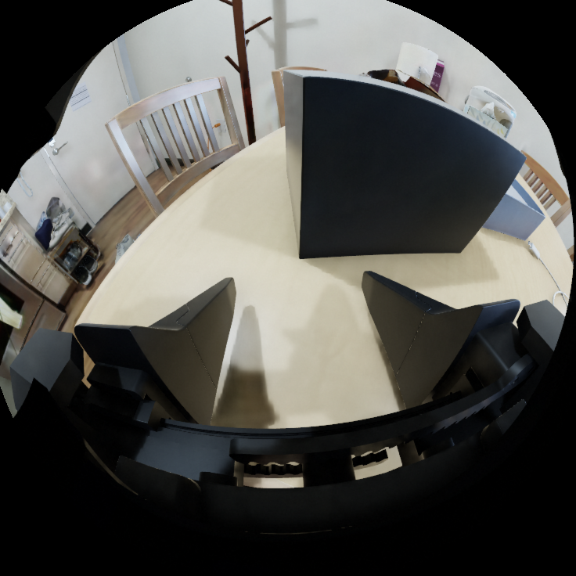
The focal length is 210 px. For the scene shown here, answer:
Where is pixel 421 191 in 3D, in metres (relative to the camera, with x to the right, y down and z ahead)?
(0.074, -0.054, 0.091)

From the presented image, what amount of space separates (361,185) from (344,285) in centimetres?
6.2

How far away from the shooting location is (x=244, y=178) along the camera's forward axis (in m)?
0.19

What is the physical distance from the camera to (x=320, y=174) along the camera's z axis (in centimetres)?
8.5

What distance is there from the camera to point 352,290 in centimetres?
12.8

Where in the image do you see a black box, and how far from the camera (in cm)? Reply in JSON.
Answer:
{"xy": [360, 159], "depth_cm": 7.8}

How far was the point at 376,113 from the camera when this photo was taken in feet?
0.19

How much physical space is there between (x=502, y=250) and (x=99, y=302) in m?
0.41

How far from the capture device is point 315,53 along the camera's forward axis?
0.59m

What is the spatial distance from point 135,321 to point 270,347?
98 mm

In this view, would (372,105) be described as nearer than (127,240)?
Yes

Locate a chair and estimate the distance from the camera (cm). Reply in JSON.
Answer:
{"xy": [178, 94], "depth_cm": 41.8}

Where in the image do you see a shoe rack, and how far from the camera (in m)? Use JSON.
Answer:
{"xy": [70, 257], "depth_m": 0.980}

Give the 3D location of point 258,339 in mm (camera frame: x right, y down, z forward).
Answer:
(-16, 29, 114)

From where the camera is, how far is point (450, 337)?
0.162 feet

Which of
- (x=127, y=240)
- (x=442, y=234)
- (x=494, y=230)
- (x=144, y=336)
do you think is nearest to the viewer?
(x=144, y=336)

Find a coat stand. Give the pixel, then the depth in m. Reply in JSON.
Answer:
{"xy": [250, 119], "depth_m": 0.826}

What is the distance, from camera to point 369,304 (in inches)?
4.06

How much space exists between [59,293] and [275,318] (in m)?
1.81

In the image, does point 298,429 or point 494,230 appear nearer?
point 298,429

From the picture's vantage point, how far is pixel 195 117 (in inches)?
20.70
